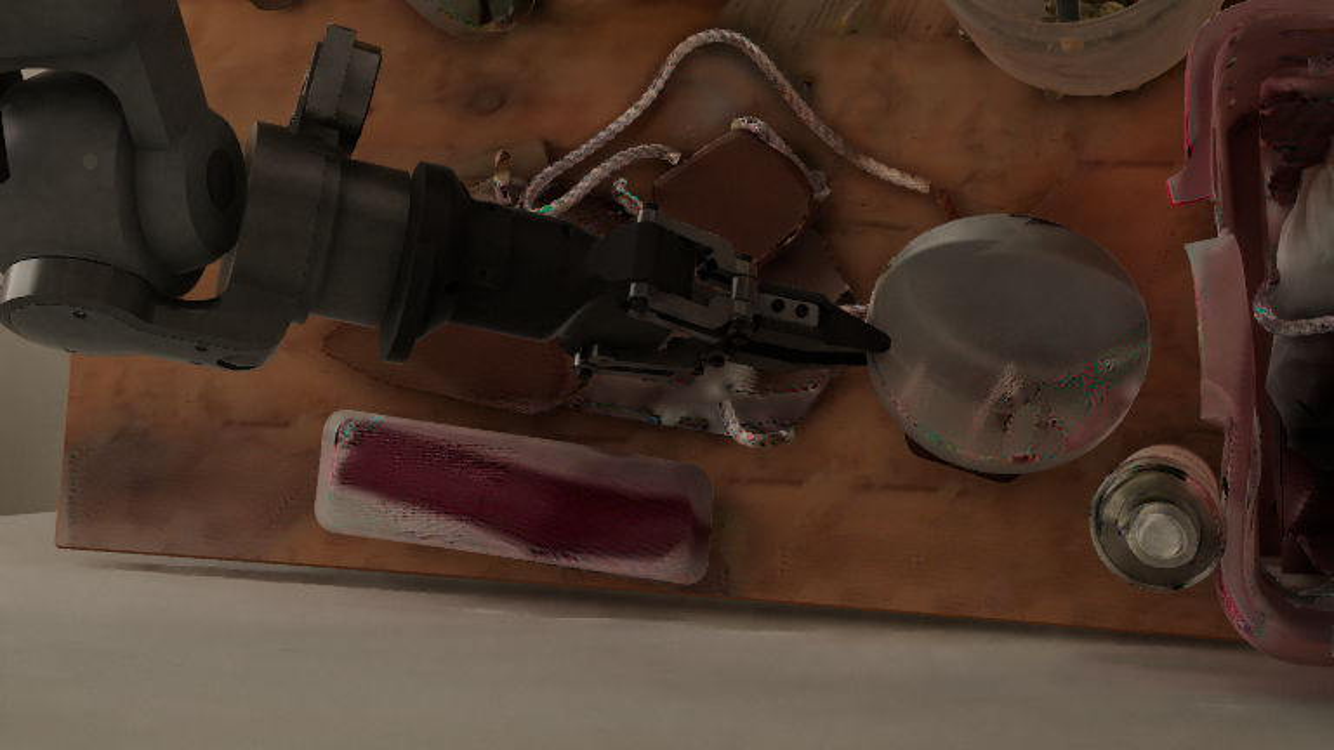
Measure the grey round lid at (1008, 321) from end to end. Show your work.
Actual span: about 11.0 cm
Opposite edges: (1008, 213), (1008, 473)
Span in the image = 473 - 213 = 260 px
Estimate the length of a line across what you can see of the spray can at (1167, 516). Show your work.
Actual span: about 4.9 cm
Opposite edges: (1091, 538), (1220, 502)
Span in the image = sqrt((1220 - 1091)^2 + (538 - 502)^2) = 134 px
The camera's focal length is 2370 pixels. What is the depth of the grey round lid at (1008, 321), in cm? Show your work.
Depth = focal length * actual span / span in the image = 2370 * 11.0 / 260 = 100.3 cm
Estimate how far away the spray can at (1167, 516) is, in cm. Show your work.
Depth = focal length * actual span / span in the image = 2370 * 4.9 / 134 = 86.7 cm
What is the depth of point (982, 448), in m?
0.937
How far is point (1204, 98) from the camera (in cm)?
89.5
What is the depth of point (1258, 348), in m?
1.012
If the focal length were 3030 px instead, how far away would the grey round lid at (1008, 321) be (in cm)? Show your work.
Depth = focal length * actual span / span in the image = 3030 * 11.0 / 260 = 128.2 cm
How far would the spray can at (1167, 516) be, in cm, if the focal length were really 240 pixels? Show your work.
Depth = focal length * actual span / span in the image = 240 * 4.9 / 134 = 8.8 cm
